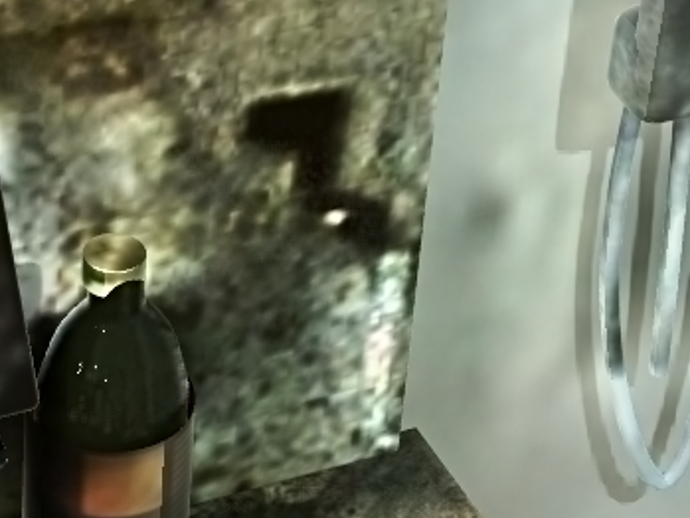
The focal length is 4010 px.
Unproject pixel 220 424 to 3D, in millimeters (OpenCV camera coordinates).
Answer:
(-67, 89, 2153)

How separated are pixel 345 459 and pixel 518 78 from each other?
0.234 m

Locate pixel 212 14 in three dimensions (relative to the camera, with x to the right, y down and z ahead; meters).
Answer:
(-0.065, -0.120, 1.974)

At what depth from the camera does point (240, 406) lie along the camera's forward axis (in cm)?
215.1

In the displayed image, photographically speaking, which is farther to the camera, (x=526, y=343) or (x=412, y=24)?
(x=526, y=343)

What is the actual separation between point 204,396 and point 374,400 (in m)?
0.109

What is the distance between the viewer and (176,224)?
2.049 metres

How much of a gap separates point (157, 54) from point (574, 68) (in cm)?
29.8

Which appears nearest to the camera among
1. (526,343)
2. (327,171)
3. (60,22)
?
(60,22)

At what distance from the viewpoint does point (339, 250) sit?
2.112 m

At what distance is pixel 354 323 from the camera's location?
215.1cm

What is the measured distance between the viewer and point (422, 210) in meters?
2.121

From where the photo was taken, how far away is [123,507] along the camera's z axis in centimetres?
198.7

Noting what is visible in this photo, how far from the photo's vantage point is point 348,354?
7.100 feet

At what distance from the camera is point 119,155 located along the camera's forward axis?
78.86 inches

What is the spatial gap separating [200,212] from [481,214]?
0.221 metres

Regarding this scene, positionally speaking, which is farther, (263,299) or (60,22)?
(263,299)

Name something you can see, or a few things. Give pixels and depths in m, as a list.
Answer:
- dark bottle [89, 489]: 1.979 m
